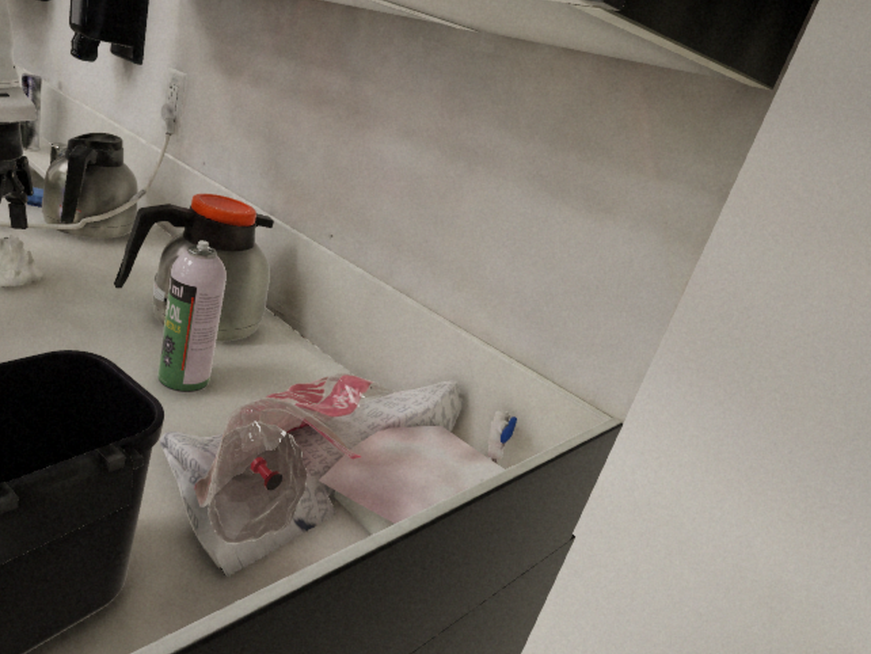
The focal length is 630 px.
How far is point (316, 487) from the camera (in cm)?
62.1
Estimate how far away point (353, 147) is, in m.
0.875
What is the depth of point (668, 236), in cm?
58.6
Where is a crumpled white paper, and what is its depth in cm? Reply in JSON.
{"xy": [3, 258], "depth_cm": 89.6}
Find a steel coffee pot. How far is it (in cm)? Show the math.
Location: (82, 168)
Opposite edges: (43, 197), (127, 166)
Size in pixels = √((127 − 43)² + (197 − 166)²) = 90 px
Actual size ≈ 15.5 cm
Depth = focal length × actual size ÷ size in pixels = 630 × 15.5 ÷ 90 = 108.5 cm
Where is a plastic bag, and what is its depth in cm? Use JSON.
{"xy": [247, 506], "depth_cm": 48.9}
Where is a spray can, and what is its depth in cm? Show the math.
Location: (200, 292)
Opposite edges: (182, 391), (203, 241)
Size in pixels = √((203 − 182)² + (391 − 241)²) = 151 px
Actual size ≈ 18.5 cm
Depth = focal length × actual size ÷ size in pixels = 630 × 18.5 ÷ 151 = 77.2 cm
